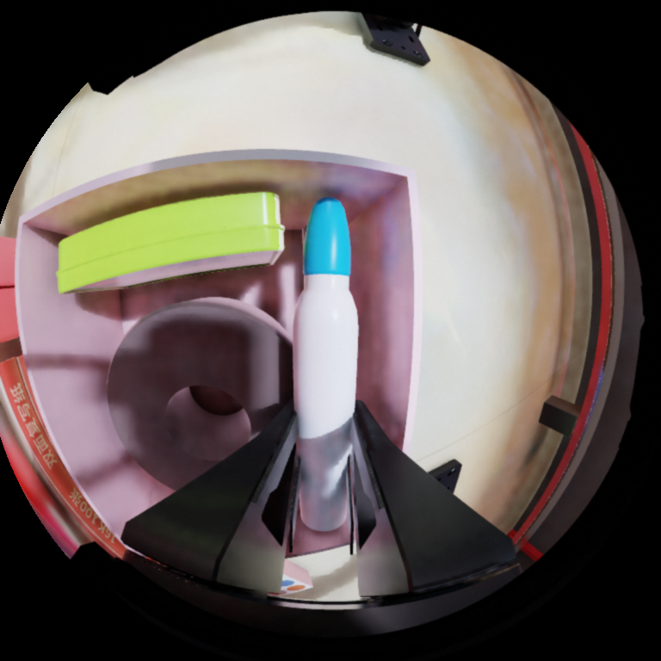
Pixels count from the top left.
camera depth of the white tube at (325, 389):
3 inches
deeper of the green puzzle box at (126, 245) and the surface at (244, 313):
The surface at (244, 313)
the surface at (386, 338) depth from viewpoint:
4 inches
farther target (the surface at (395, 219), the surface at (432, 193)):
The surface at (432, 193)
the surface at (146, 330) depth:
3 inches
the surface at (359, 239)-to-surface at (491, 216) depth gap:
3 inches
